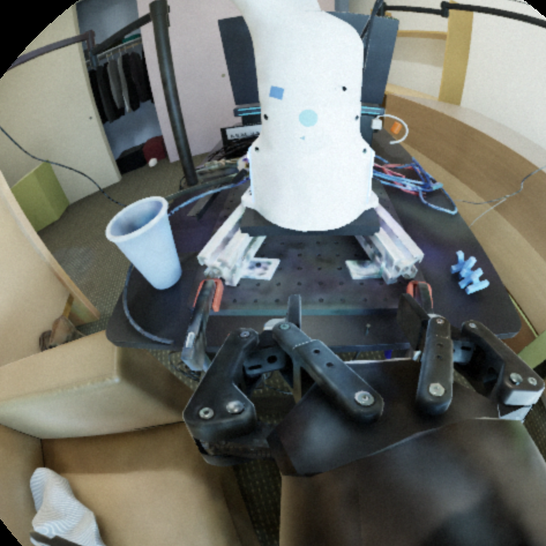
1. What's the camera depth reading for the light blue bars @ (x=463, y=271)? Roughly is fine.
28cm
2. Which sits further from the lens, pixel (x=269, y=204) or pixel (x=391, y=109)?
pixel (x=391, y=109)
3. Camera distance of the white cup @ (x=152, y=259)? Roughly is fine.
30cm
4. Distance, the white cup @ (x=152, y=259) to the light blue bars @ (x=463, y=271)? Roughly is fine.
40cm
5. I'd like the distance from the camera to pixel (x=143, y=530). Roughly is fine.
29cm
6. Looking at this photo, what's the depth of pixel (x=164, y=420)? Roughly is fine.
47cm
